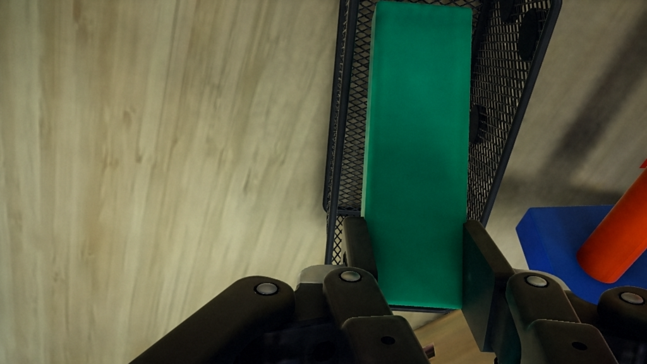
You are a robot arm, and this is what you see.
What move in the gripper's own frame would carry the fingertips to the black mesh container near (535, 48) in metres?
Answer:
right by 0.039 m, up by 0.056 m, forward by 0.020 m
